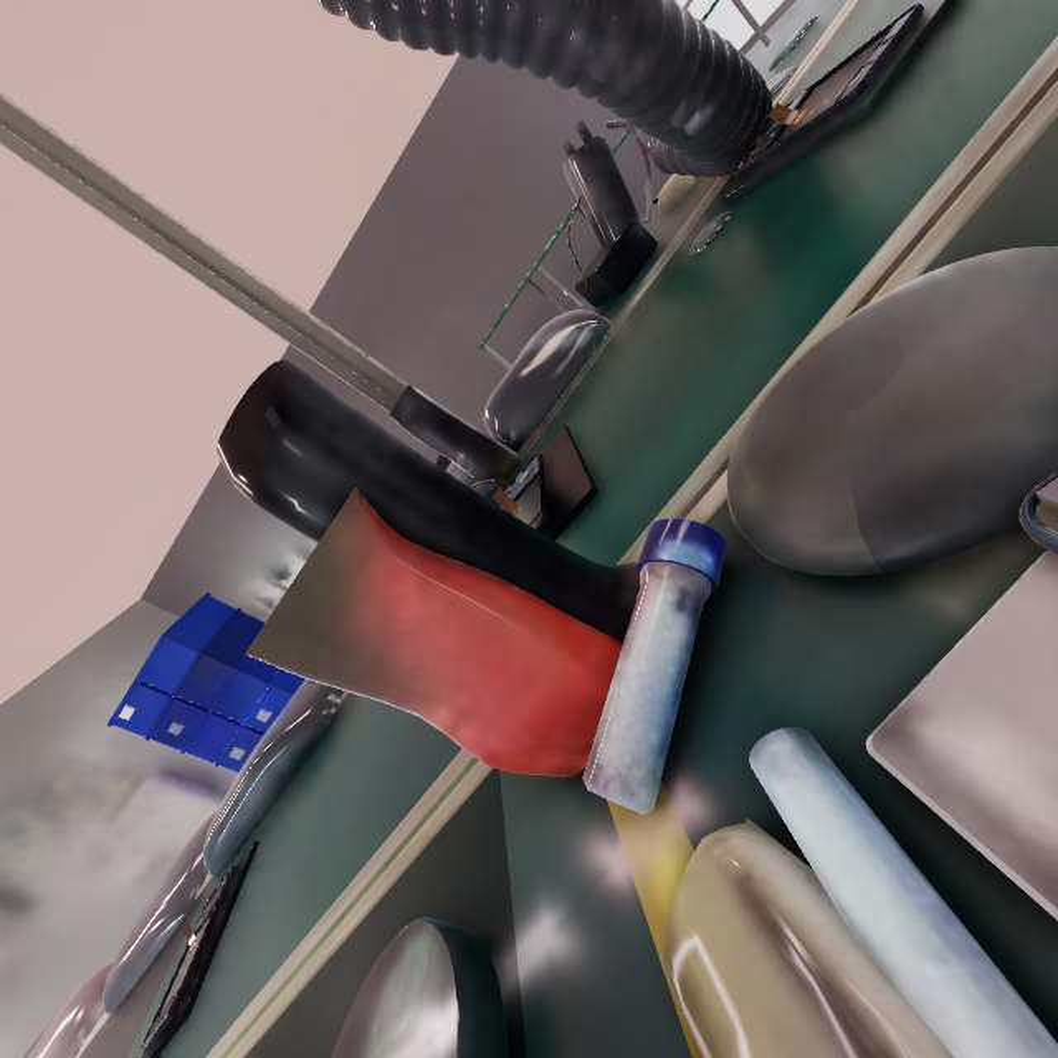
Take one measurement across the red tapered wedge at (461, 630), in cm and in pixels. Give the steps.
Physical size ≈ 7.1 cm
Opposite edges: (413, 714), (493, 575)
Size in pixels = √((493 - 413)² + (714 - 575)²) = 160 px
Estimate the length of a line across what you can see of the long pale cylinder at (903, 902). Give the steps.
Physical size ≈ 1.8 cm
Opposite edges: (858, 939), (928, 882)
Size in pixels = √((928 - 858)² + (939 - 882)²) = 90 px
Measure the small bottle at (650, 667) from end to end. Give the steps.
Physical size ≈ 9.0 cm
Opposite edges: (615, 803), (678, 563)
Size in pixels = √((678 - 615)² + (803 - 563)²) = 248 px
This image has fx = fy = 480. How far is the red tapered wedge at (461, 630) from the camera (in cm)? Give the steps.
Distance from the camera = focal length × physical size / size in pixels = 480 × 7.1 / 160 = 21.3 cm
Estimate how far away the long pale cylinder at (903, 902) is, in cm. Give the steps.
Distance from the camera = focal length × physical size / size in pixels = 480 × 1.8 / 90 = 9.6 cm
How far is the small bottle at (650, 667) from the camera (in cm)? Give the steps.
Distance from the camera = focal length × physical size / size in pixels = 480 × 9.0 / 248 = 17.4 cm
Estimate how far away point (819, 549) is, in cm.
15.8
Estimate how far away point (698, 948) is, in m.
0.132
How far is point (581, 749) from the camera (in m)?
0.210
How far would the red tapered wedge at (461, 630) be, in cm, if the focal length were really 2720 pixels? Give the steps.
Distance from the camera = focal length × physical size / size in pixels = 2720 × 7.1 / 160 = 120.7 cm
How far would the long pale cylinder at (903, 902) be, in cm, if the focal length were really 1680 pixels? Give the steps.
Distance from the camera = focal length × physical size / size in pixels = 1680 × 1.8 / 90 = 33.6 cm
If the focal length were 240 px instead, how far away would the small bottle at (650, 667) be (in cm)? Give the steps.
Distance from the camera = focal length × physical size / size in pixels = 240 × 9.0 / 248 = 8.7 cm
